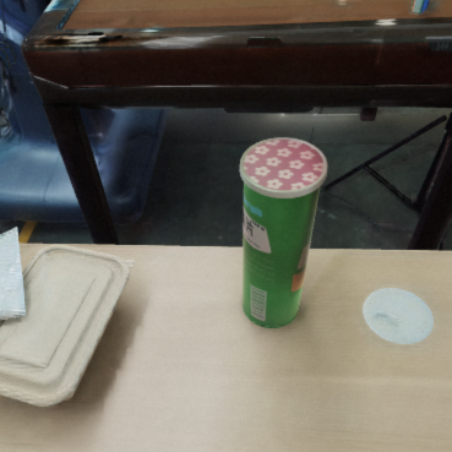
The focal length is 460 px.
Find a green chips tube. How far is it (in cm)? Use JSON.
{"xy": [266, 254], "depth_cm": 41.6}
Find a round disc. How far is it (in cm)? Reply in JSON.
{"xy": [412, 315], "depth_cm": 50.3}
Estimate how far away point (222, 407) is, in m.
0.454
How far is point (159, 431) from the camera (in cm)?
44.4
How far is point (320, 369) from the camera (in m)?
0.472
